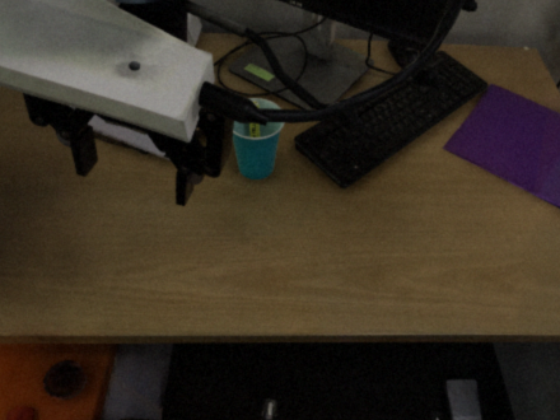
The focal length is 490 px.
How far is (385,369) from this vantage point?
1.412 meters

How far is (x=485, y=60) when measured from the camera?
1.102m

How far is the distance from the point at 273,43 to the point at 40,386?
0.822 metres

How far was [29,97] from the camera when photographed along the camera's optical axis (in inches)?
13.49

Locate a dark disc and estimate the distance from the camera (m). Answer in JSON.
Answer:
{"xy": [64, 383], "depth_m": 0.852}

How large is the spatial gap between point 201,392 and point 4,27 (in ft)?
4.251

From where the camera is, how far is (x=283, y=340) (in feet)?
2.312

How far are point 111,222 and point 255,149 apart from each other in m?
0.261

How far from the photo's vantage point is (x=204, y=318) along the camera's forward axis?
70.3 cm

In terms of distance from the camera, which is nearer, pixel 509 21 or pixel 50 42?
pixel 50 42

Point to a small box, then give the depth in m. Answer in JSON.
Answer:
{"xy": [466, 395], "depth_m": 1.340}

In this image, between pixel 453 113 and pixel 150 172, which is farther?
pixel 453 113

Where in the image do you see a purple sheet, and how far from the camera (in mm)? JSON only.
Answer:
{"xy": [490, 141], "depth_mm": 932}

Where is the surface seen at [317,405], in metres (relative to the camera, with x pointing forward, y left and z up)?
(1.348, -0.106, -0.547)

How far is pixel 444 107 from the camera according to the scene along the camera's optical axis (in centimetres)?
96.7

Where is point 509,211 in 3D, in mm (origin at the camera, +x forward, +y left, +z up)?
(834, -404, -4)

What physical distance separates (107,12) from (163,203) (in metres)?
0.616

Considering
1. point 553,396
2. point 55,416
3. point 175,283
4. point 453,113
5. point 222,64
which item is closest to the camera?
point 175,283

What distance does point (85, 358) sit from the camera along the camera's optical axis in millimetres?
891

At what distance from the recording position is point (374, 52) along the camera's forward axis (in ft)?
3.628
